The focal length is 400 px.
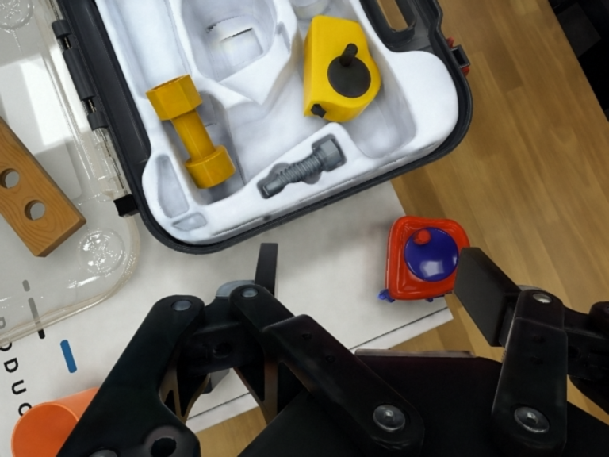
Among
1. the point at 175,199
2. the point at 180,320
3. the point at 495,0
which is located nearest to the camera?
the point at 180,320

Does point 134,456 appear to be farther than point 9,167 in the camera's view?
No

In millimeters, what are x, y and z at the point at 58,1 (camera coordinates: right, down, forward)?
(-165, -152, 266)

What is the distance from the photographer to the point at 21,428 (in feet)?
0.74

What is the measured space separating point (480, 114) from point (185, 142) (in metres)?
0.32

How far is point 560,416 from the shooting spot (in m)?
0.07

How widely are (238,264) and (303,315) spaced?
191 millimetres

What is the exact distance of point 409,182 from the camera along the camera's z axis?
0.41 m

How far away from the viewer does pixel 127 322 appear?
0.28m

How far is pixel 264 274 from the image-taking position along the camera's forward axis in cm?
13.3

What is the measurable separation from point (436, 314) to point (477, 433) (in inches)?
8.44

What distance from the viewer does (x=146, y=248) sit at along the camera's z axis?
287mm

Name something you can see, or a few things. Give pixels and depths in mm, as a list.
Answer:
- grey toy bolt [294, 174]: 246 mm
- brown wooden block [55, 229]: 273 mm
- yellow toy tape measure [345, 82]: 261 mm

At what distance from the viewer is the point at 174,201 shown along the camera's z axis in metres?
0.25

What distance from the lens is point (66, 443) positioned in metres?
0.07

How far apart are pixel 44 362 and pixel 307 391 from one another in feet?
0.89

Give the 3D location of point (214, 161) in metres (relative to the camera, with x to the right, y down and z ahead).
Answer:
(-0.057, -0.042, 0.249)

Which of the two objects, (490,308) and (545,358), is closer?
(545,358)
